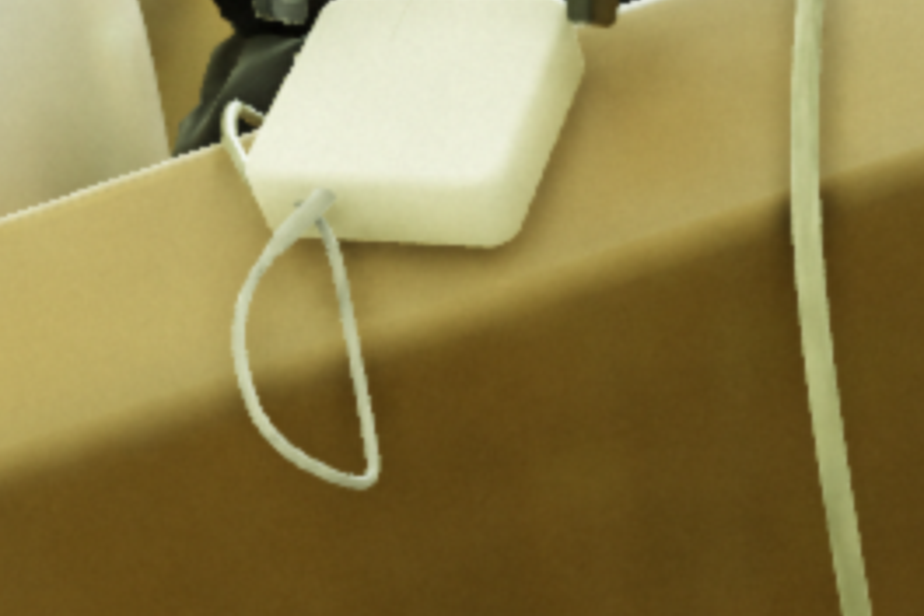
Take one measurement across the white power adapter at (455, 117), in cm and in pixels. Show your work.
Physical size: about 7.8 cm
Endpoints: (269, 113), (562, 120)
Apparent size = sqrt((562 - 269)^2 + (120 - 113)^2) = 293 px
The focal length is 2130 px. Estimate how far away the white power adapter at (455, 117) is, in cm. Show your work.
Depth = focal length * physical size / apparent size = 2130 * 7.8 / 293 = 56.7 cm
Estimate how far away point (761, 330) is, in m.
0.559
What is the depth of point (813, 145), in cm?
52.8
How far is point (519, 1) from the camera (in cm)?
57.2
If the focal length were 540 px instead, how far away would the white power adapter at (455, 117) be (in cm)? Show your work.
Depth = focal length * physical size / apparent size = 540 * 7.8 / 293 = 14.4 cm
